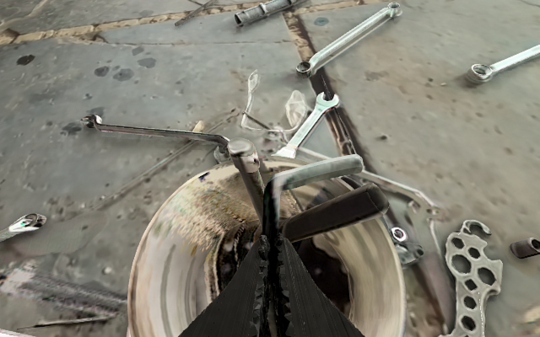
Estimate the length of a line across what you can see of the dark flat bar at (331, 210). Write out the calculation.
Actual span ≈ 1.6 cm
Edges: (327, 201), (339, 229)
Span in the image = √((339 - 327)² + (229 - 201)²) = 30 px
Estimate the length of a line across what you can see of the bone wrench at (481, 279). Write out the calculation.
Actual span ≈ 4.3 cm
Edges: (452, 277), (501, 281)
Span in the image = √((501 - 452)² + (281 - 277)²) = 49 px
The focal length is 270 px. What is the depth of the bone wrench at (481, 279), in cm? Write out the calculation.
Distance = focal length × actual span / span in the image = 270 × 4.3 / 49 = 23.7 cm
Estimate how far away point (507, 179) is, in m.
0.306
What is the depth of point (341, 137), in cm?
34.5
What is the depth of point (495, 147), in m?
0.328
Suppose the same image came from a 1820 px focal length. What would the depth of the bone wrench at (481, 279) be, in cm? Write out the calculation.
Distance = focal length × actual span / span in the image = 1820 × 4.3 / 49 = 159.7 cm
